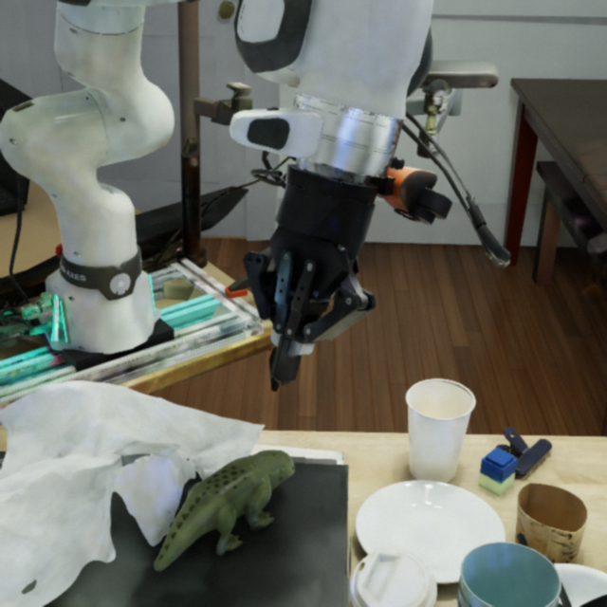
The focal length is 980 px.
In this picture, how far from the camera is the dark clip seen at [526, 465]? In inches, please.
49.1 inches
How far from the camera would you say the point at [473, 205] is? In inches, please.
31.8 inches
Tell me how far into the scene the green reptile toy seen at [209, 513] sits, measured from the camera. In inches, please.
31.5 inches
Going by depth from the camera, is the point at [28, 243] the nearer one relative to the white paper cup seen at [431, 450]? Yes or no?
No
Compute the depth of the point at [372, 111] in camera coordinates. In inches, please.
28.6 inches
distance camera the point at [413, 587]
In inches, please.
40.8 inches
